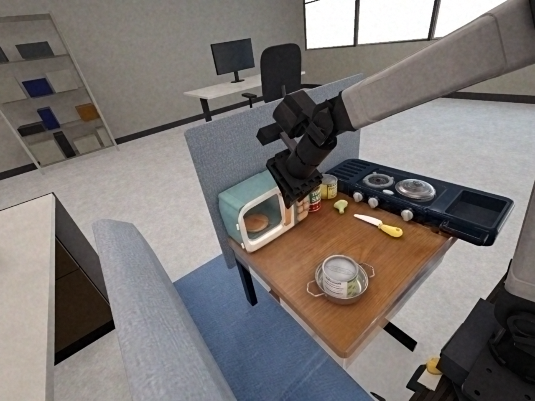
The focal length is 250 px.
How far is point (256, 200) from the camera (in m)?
0.567
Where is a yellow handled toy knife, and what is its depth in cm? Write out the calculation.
Position in the image: (397, 230)
Opposite edges: (354, 214), (402, 234)
Apparent size = sqrt((402 - 354)^2 + (234 - 214)^2) = 52 px
Physical size: about 13.2 cm
Depth = focal length * physical size / apparent size = 250 * 13.2 / 52 = 63.5 cm
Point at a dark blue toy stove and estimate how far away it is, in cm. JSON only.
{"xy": [363, 177], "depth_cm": 77.7}
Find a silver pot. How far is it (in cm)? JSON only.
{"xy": [363, 277], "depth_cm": 49.8}
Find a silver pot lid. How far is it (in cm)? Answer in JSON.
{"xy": [414, 192], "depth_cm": 64.3}
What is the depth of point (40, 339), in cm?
53.5
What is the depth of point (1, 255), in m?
0.810
